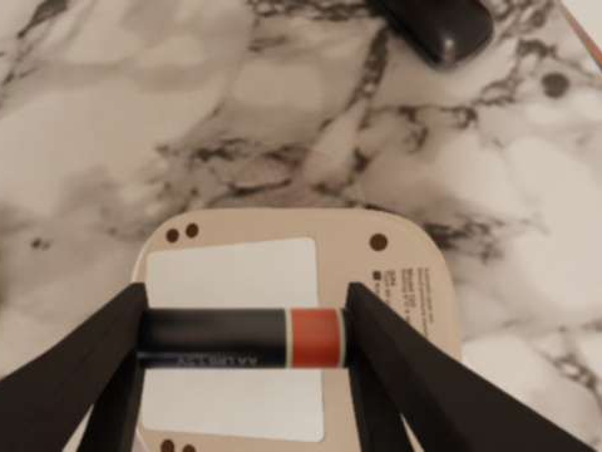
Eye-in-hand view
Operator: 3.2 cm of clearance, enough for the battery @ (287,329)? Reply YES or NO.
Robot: YES
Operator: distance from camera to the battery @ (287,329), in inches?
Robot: around 4.0 in
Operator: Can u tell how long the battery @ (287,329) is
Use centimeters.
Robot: around 4.8 cm
